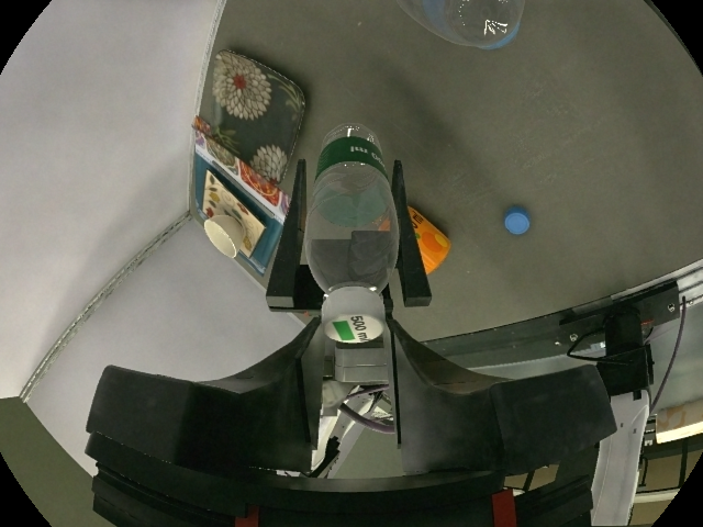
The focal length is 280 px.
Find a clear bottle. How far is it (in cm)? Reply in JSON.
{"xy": [338, 203], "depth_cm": 15.8}
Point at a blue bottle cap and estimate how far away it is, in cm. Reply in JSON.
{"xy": [515, 224], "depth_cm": 28.9}
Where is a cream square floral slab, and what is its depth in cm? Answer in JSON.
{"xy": [253, 232], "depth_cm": 63.1}
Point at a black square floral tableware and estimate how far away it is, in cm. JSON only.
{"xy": [245, 129], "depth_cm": 41.7}
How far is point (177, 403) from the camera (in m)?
0.03
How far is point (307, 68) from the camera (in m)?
0.30
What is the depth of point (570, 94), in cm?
16.9
